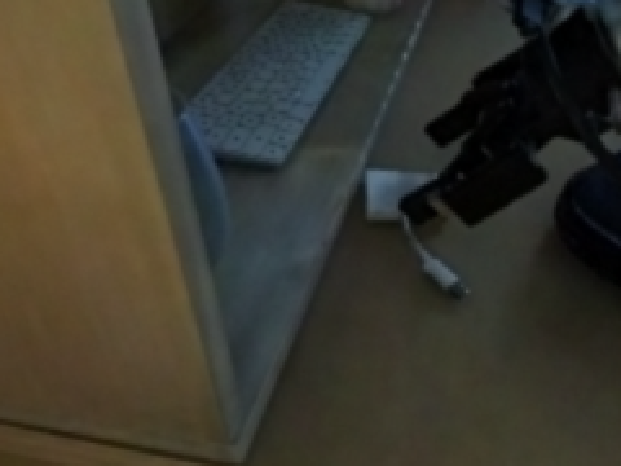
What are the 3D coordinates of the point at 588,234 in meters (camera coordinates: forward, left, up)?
(0.379, -0.179, -0.001)

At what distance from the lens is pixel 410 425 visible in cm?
33.2

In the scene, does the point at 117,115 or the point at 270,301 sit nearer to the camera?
the point at 117,115

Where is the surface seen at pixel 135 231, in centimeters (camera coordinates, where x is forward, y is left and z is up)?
(23.0, 5.7, 0.2)

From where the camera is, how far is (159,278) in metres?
0.244

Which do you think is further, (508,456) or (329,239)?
(329,239)

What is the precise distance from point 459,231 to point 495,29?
0.346m

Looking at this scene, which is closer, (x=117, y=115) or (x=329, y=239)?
(x=117, y=115)

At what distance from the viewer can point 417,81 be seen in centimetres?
59.0

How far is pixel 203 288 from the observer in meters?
0.257

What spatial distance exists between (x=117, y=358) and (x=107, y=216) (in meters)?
0.086

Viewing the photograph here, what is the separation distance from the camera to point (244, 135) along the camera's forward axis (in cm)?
49.3

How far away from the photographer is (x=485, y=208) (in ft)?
1.152

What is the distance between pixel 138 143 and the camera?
0.201 metres

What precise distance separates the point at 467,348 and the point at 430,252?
8.0 centimetres

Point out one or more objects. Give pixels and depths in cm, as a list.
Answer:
- white adapter (381, 203): 44.7 cm
- white keyboard (298, 42): 60.5 cm

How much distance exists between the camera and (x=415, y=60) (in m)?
0.621

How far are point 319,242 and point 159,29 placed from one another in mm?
331
